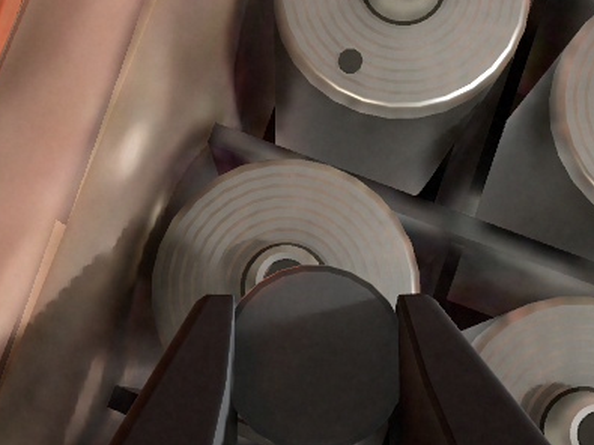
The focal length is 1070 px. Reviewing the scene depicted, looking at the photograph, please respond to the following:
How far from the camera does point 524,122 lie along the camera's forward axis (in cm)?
15.7

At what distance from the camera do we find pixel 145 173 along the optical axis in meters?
0.12

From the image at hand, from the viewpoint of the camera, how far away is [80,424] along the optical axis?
0.436ft

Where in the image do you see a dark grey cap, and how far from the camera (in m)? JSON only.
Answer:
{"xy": [330, 360], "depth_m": 0.095}

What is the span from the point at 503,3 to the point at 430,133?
2.1 cm

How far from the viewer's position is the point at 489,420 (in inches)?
2.88

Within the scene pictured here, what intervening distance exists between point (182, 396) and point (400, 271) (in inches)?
2.44

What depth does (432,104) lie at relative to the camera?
0.453 ft

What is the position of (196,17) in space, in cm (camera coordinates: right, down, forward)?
(-1.1, -2.3, 11.9)

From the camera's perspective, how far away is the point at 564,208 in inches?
5.87

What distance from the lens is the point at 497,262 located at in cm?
16.0

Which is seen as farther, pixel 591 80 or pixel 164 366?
pixel 591 80

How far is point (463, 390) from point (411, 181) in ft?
0.37

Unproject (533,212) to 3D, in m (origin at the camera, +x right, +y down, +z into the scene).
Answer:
(0.036, -0.001, 0.162)

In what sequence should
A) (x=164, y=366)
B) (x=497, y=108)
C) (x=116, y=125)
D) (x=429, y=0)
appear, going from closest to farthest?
(x=164, y=366)
(x=116, y=125)
(x=429, y=0)
(x=497, y=108)

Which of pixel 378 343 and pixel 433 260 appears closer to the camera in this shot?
pixel 378 343

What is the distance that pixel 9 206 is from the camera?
3.76 inches

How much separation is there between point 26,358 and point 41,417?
0.62 inches
